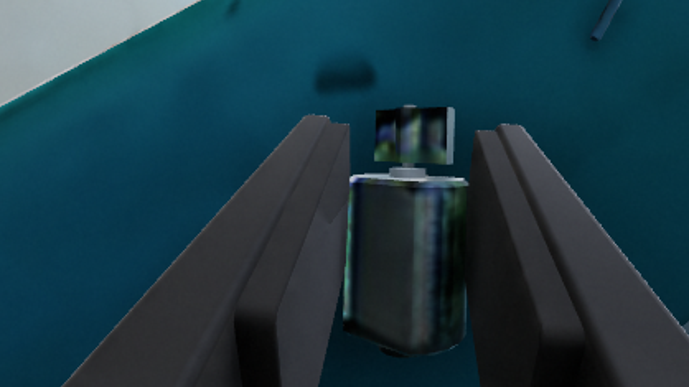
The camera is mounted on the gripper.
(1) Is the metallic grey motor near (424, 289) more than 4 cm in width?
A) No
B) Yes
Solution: A
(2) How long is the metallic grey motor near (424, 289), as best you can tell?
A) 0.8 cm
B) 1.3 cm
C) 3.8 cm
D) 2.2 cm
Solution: C
